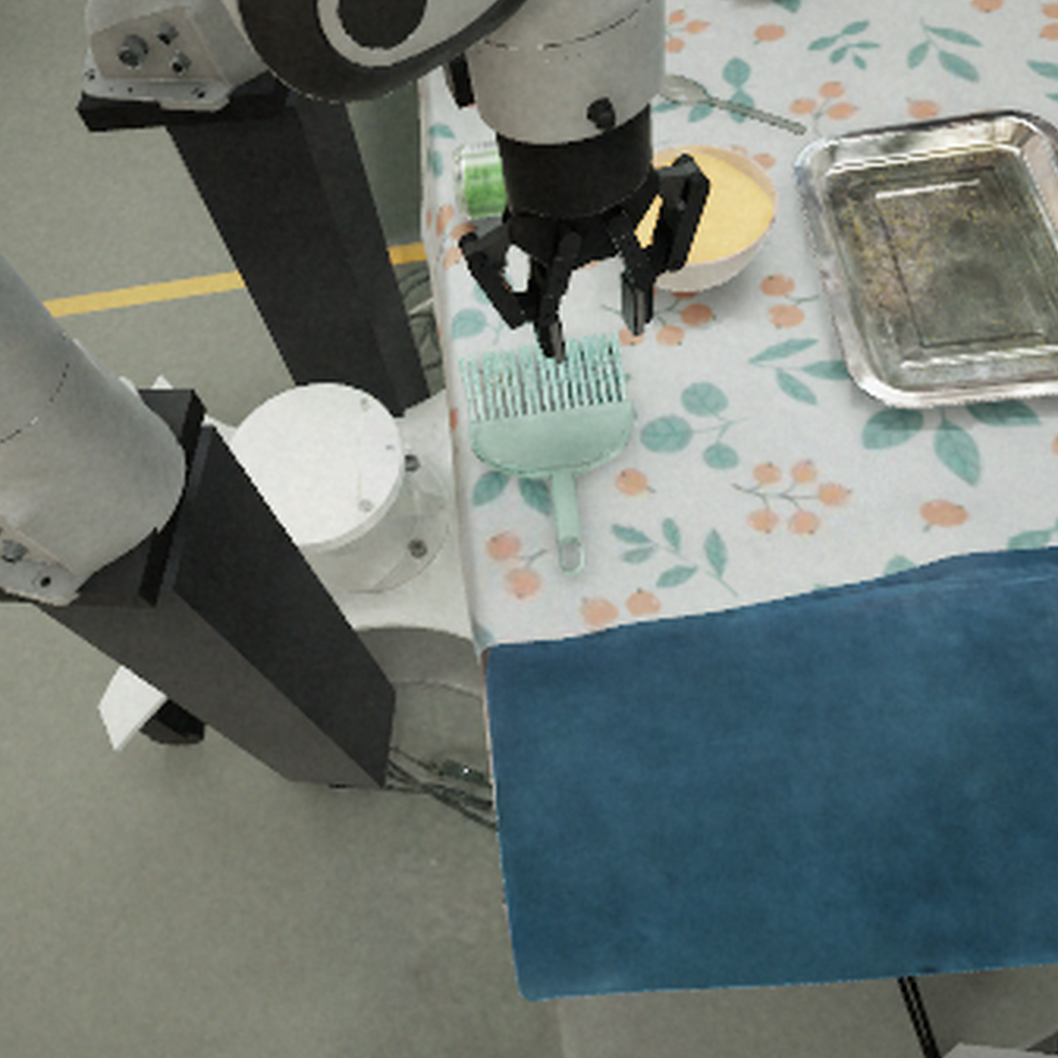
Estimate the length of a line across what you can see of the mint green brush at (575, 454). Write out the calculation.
Physical size ≈ 9.4 cm
Opposite edges: (488, 467), (624, 448)
Size in pixels = √((624 - 488)² + (467 - 448)²) = 137 px
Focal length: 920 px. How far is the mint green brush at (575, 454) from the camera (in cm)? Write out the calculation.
Depth = focal length × physical size / size in pixels = 920 × 9.4 / 137 = 63.1 cm
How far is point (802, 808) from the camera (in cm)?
51.8
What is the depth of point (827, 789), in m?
0.520
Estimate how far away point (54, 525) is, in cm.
60.0
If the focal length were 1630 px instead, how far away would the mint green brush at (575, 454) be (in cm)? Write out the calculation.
Depth = focal length × physical size / size in pixels = 1630 × 9.4 / 137 = 111.8 cm
